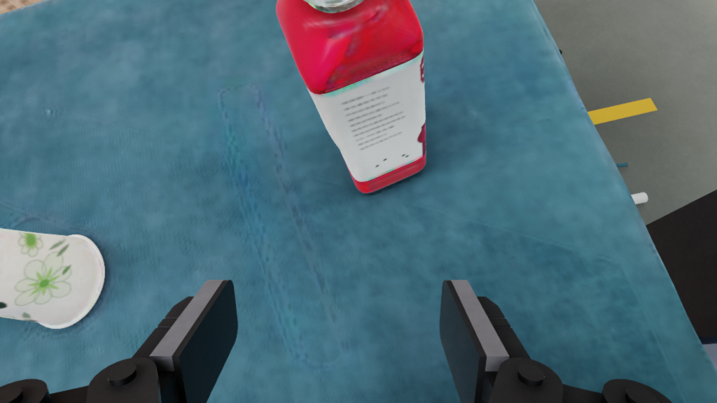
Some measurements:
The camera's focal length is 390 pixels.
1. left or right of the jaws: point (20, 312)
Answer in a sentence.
To grasp point (20, 312), the jaws have to slide left.
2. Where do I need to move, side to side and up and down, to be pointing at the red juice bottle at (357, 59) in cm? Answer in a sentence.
Lining the jaws up with the red juice bottle at (357, 59) requires a translation of 0.6 centimetres right and 7.7 centimetres up.
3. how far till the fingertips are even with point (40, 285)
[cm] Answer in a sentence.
Counting only the direction the gripper points, point (40, 285) is ahead of the jaw tips by 13.4 centimetres.
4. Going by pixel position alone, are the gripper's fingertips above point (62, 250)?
No.
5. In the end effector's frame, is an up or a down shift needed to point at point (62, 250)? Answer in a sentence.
In the gripper's frame, the vertical direction toward point (62, 250) is down.
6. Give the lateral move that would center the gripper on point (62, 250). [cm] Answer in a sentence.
In the left-right direction, point (62, 250) is displaced from the claw by 21.7 centimetres left.
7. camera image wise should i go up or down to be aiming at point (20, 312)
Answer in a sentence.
Aiming the end effector at point (20, 312) requires, in the camera image, a move down.
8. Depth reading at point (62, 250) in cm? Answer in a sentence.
The camera is separated from point (62, 250) by 29.5 centimetres.
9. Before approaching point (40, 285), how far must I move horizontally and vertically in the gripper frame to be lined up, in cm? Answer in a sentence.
The in-plane displacement from the gripper axis to point (40, 285) amounts to 21.6 centimetres left and 7.0 centimetres down.
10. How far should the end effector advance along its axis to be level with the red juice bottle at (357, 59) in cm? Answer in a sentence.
Looking down the gripper's axis, the fingertips are behind the red juice bottle at (357, 59) by 7.2 centimetres.
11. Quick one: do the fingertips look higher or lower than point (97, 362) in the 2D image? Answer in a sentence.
In the 2D image, the fingertips appear higher than point (97, 362).
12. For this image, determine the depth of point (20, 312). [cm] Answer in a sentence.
From the lens, point (20, 312) is about 27.3 centimetres away.
